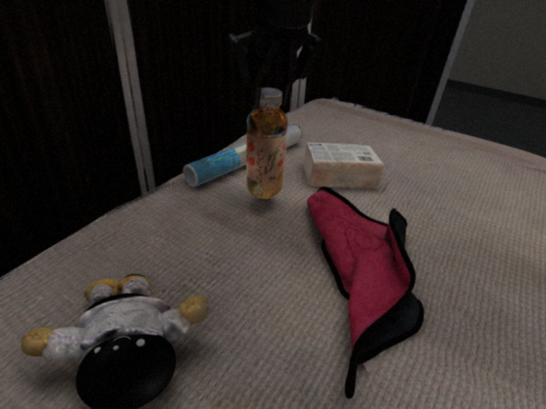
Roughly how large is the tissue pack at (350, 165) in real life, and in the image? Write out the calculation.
True span: about 16.0 cm
Edge pixels: (302, 164), (383, 167)
Span in pixels = sqrt((383 - 302)^2 + (167 - 164)^2) = 81 px
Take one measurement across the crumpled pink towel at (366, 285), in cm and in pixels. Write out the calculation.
True span: about 9.9 cm
Edge pixels: (339, 291), (415, 276)
Span in pixels = sqrt((415 - 339)^2 + (291 - 276)^2) = 77 px
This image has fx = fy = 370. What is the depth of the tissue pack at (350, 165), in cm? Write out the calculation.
Distance from the camera = focal length * true span / span in pixels = 370 * 16.0 / 81 = 73.1 cm
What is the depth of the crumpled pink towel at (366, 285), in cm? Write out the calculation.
Distance from the camera = focal length * true span / span in pixels = 370 * 9.9 / 77 = 47.6 cm
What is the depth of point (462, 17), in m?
1.203
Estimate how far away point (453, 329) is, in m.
0.468
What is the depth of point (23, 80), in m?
0.687
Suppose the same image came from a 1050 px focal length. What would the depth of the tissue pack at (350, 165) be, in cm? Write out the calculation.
Distance from the camera = focal length * true span / span in pixels = 1050 * 16.0 / 81 = 207.4 cm
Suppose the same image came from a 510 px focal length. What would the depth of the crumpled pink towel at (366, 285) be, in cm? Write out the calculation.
Distance from the camera = focal length * true span / span in pixels = 510 * 9.9 / 77 = 65.6 cm
